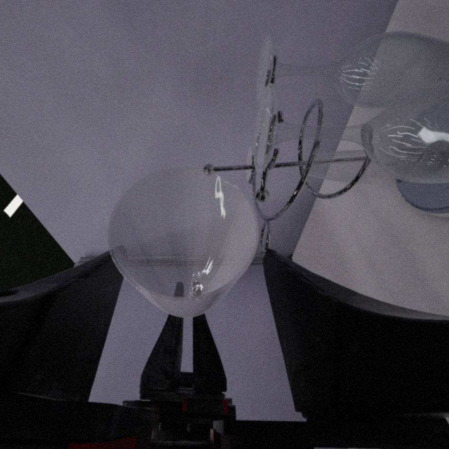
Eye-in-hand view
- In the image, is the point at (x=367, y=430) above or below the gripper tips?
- Below.
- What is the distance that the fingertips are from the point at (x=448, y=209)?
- 33.5 centimetres.
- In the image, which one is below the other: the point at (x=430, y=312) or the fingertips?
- The point at (x=430, y=312).
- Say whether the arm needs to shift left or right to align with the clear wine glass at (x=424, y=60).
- Right.
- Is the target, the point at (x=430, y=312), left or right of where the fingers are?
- Right.
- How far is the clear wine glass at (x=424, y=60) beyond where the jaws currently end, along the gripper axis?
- 21.6 centimetres.
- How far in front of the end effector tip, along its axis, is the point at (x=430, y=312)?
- 4.5 centimetres.
